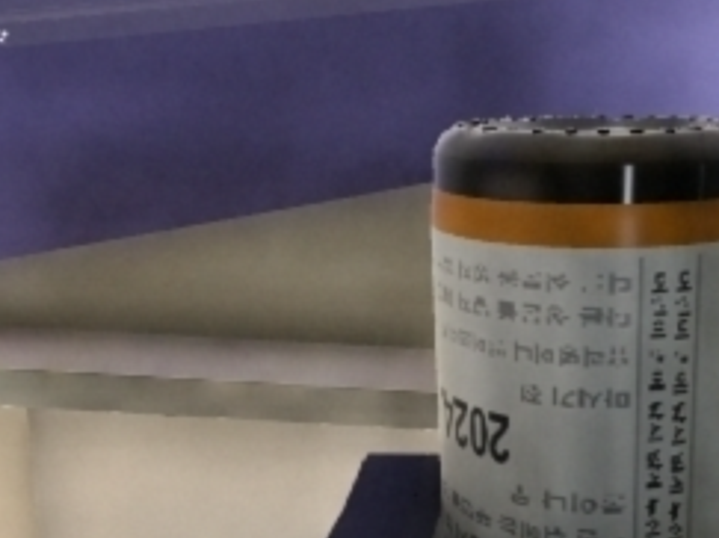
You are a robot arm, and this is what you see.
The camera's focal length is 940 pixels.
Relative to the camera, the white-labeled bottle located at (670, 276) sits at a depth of 0.053 m.
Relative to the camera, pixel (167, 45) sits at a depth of 0.170 m.
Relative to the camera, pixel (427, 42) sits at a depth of 0.161 m.
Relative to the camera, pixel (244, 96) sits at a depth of 0.169 m.
